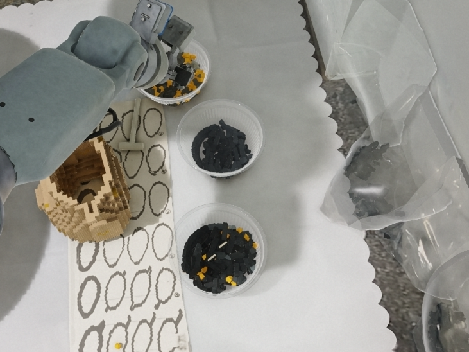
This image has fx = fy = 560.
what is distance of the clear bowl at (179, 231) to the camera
85.0 cm

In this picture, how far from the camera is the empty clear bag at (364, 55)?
87.1 cm

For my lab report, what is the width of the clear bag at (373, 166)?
21.4 cm

